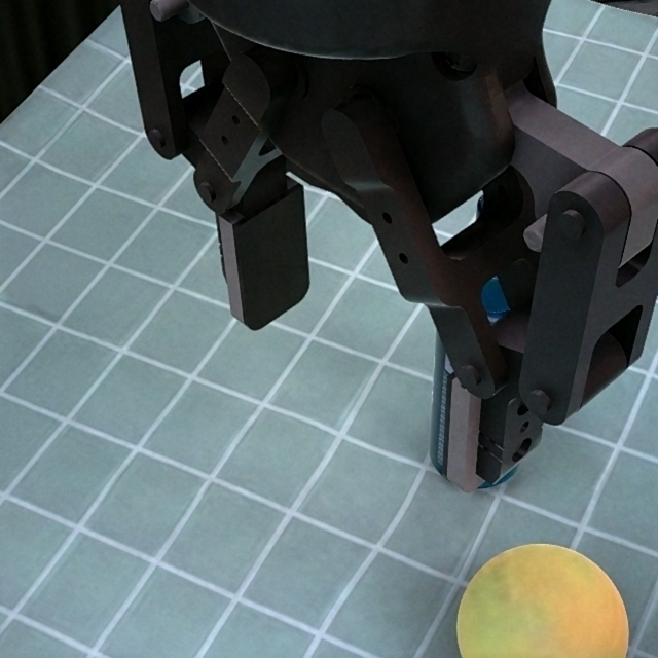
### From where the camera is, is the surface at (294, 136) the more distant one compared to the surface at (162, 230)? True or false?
false

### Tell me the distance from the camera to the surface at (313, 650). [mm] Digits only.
535

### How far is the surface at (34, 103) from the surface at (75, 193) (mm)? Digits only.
75

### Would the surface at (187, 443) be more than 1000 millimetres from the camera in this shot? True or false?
false

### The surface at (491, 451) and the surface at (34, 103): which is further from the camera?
surface at (34, 103)

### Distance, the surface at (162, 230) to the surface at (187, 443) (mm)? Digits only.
139

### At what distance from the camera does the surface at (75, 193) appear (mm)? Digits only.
718

